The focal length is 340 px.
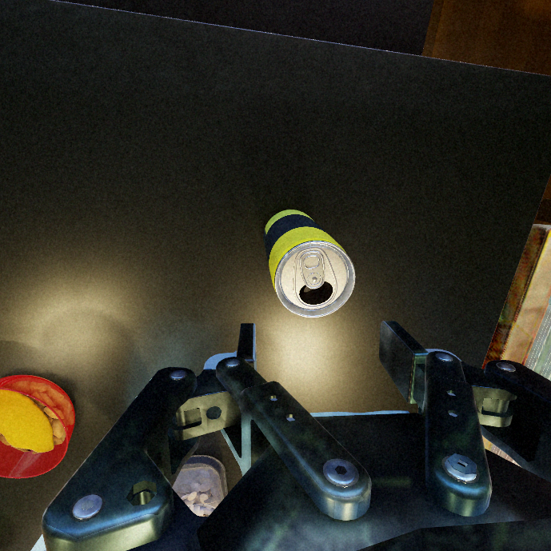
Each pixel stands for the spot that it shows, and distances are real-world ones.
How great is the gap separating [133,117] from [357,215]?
0.233 metres

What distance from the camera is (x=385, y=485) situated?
72 millimetres

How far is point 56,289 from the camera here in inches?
14.04

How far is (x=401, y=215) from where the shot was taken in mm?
355

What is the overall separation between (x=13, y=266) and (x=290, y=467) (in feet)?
1.273

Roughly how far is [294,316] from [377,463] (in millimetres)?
307

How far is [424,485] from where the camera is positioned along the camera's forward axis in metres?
0.071

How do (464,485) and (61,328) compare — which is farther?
(61,328)

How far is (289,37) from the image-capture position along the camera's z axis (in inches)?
11.73

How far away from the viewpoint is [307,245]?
22.0cm

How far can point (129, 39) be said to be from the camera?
0.955 feet

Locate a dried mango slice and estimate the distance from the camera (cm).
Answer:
(9, 408), 36.9 cm

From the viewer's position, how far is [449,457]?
7.2cm

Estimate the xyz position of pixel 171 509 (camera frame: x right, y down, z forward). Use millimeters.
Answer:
(-21, 48, 69)

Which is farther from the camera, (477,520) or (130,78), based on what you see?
(130,78)

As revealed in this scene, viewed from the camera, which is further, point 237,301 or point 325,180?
point 237,301

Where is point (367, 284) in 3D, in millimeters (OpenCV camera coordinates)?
(103, 10, 378)

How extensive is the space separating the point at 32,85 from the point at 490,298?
510 mm

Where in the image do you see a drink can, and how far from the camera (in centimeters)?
(306,269), 22.2 centimeters
